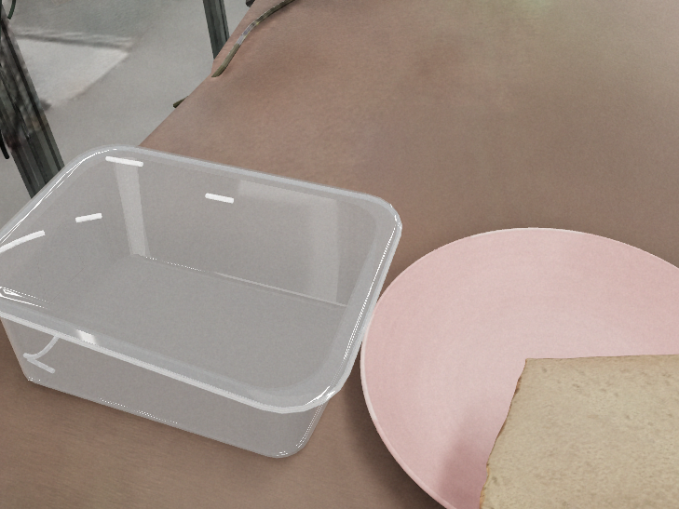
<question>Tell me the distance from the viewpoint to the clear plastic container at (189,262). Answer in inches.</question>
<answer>14.8</answer>
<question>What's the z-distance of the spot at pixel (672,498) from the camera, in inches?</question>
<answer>8.6</answer>
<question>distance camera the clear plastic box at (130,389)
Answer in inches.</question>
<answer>14.3</answer>
